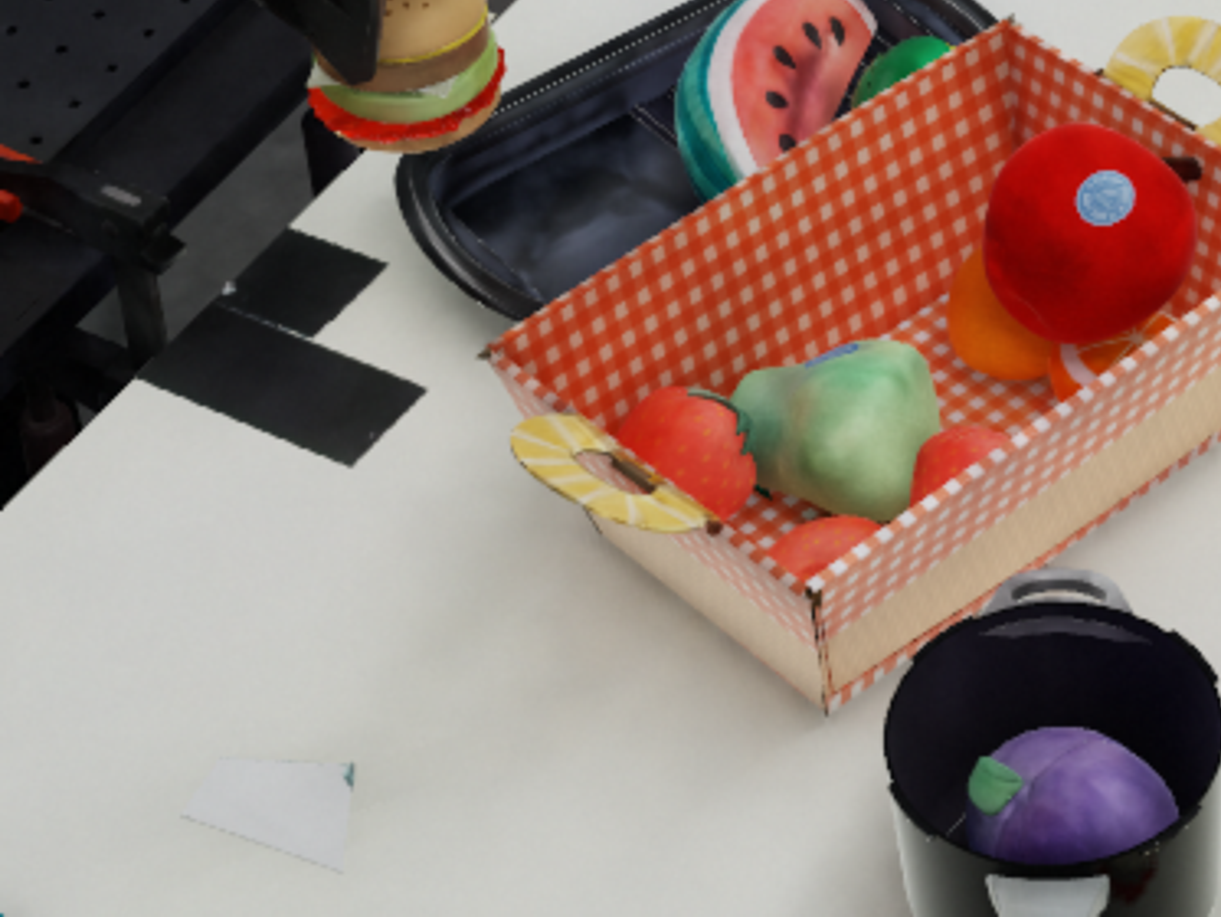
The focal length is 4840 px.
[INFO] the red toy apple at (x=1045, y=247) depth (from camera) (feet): 6
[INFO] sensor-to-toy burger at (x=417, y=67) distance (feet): 6
